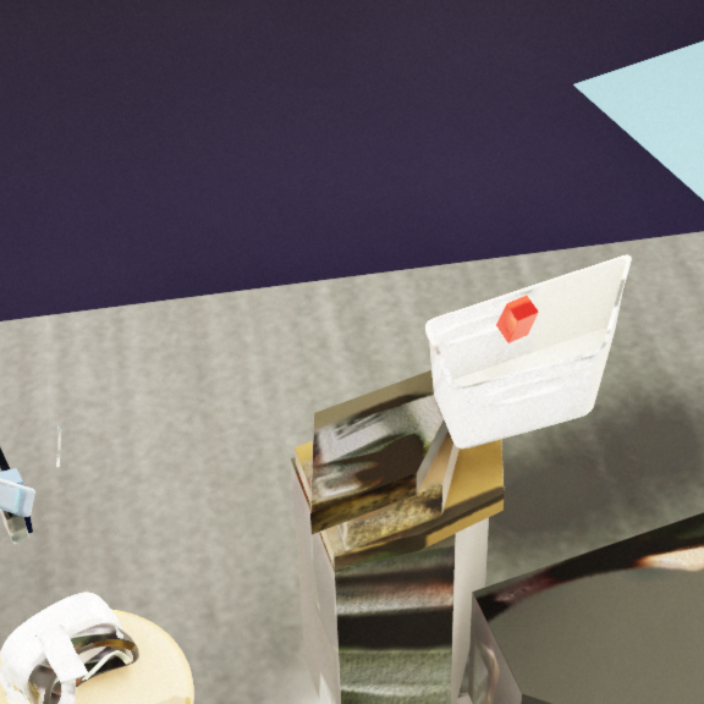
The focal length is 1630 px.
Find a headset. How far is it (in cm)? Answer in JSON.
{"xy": [34, 661], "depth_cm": 214.4}
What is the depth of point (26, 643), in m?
2.16
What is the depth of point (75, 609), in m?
2.19
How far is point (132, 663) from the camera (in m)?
2.20
